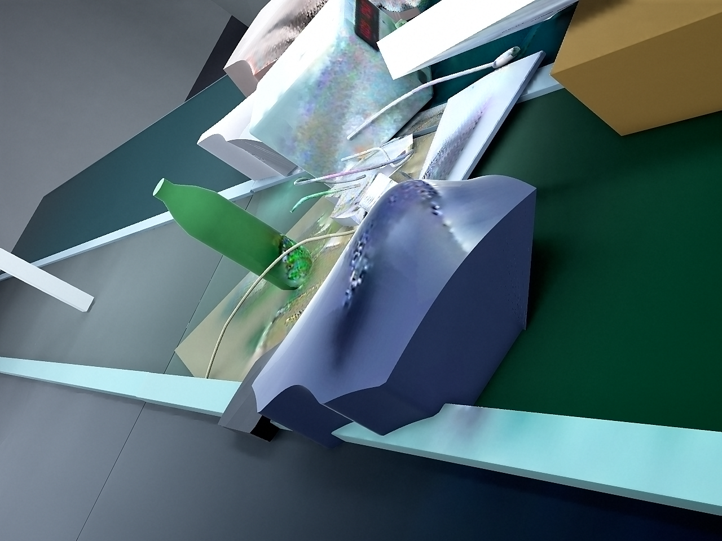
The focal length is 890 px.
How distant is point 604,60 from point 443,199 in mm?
175

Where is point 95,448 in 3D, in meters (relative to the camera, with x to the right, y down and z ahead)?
(-0.468, 0.314, 1.562)

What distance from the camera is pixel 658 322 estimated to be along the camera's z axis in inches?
25.50

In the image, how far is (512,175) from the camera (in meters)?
0.91

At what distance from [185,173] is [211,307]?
70.3 cm

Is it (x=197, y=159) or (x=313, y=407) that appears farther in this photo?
(x=197, y=159)

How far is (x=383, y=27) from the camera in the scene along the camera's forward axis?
3.789ft

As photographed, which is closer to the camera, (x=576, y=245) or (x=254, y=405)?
(x=576, y=245)

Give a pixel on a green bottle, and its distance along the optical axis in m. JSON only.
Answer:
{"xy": [261, 239], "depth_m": 1.158}

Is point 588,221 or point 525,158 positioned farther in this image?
point 525,158

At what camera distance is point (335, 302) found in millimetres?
808

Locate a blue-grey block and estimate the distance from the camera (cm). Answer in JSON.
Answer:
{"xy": [410, 290], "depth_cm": 75.2}

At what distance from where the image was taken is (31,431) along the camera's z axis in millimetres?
2011

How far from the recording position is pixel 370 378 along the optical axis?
2.458 feet

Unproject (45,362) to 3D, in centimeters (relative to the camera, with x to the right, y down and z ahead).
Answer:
(-77.0, 22.5, 217.1)

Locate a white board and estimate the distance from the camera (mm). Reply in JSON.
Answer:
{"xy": [484, 118], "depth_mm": 987}

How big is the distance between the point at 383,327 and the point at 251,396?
34.9 cm

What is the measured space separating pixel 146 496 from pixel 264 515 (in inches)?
14.26

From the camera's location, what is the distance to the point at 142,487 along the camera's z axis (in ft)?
4.21

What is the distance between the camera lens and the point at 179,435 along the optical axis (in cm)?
127.5
